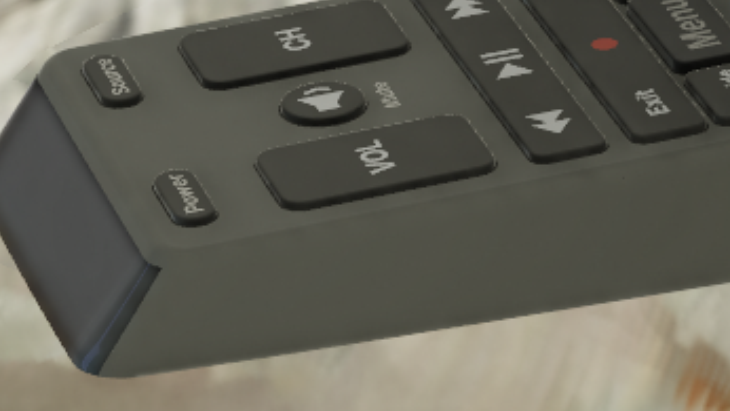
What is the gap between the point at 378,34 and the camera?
0.583m

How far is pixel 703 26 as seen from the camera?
1.900 ft

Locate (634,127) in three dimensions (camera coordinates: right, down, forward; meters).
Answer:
(0.024, -0.007, 0.563)

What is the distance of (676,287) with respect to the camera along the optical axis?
1.857ft

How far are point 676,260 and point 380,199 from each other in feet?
0.091

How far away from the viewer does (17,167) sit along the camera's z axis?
0.581 meters

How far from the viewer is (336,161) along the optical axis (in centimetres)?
56.1

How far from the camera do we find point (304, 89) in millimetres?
574

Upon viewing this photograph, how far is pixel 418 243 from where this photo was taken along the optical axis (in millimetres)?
556

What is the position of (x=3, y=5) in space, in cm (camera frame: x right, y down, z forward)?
(-4.3, -2.4, 75.6)

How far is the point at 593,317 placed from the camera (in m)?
0.767

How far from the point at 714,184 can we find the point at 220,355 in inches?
1.82

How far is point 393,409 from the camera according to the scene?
0.766 meters

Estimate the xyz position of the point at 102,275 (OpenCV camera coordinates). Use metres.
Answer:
(-0.023, 0.006, 0.558)

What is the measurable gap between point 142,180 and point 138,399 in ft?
0.631
